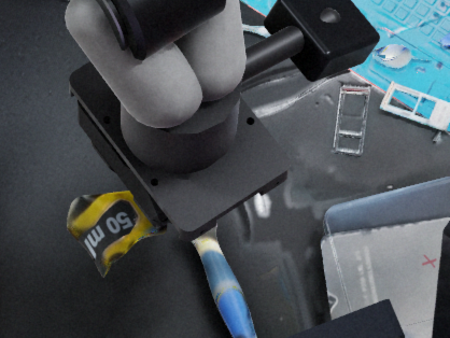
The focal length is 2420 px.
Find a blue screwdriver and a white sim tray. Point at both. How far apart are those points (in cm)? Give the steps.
Blue screwdriver: at (237, 315), depth ≈ 126.5 cm
White sim tray: at (441, 111), depth ≈ 130.5 cm
Difference in the image plane ≈ 15.4 cm
Depth difference = 130.5 - 126.5 = 4.0 cm
Total distance = √(difference in the image plane² + depth difference²) = √(15.4² + 4.0²) = 15.9 cm
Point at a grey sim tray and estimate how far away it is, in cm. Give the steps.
Location: (363, 90)
Edge pixels: (347, 154), (355, 88)
Apparent span = √((355 - 347)² + (154 - 88)²) = 66 px
True span ≈ 3.8 cm
Depth = focal length × true span / apparent span = 2420 × 3.8 / 66 = 139.3 cm
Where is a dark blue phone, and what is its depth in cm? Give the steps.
Location: (383, 211)
Edge pixels: (385, 192), (390, 224)
Apparent span = √((390 - 385)² + (224 - 192)²) = 32 px
True span ≈ 1.7 cm
Depth = focal length × true span / apparent span = 2420 × 1.7 / 32 = 128.6 cm
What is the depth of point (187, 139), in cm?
113.1
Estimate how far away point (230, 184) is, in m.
1.162
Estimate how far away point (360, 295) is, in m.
1.255
